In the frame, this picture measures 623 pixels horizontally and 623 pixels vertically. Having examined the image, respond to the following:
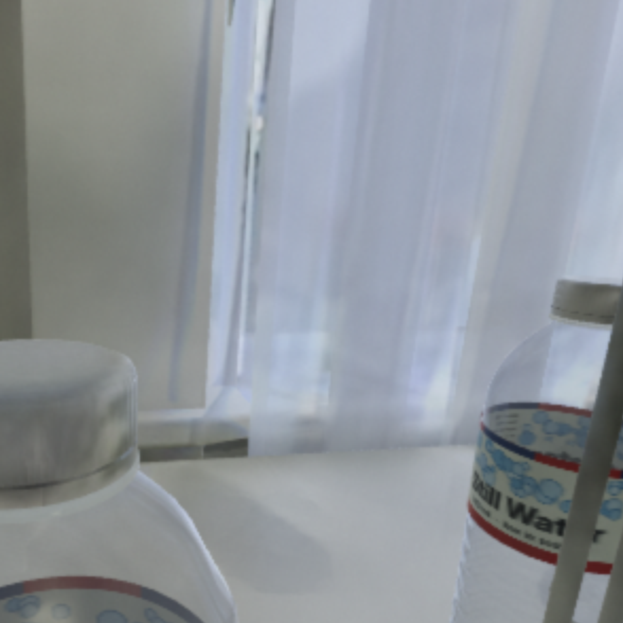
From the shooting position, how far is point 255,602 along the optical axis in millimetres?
304

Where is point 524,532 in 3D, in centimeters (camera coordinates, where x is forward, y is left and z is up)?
(21.2, -7.2, -8.0)

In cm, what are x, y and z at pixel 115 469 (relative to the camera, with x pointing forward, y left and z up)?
(6.7, 2.5, -2.0)

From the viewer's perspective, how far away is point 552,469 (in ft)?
0.674

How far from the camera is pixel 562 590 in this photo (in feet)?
0.421

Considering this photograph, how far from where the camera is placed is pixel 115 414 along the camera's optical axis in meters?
0.066

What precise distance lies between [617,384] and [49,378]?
0.104 metres

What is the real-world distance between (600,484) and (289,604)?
0.235 metres

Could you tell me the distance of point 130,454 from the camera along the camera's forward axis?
7.1 cm

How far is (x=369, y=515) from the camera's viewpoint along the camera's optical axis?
414 millimetres

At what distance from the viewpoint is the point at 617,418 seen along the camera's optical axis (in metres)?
0.121

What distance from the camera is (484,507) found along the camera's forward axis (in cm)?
22.6

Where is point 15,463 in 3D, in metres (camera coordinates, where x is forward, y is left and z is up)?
(0.058, 0.033, -0.017)

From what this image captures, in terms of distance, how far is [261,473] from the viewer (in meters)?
0.457
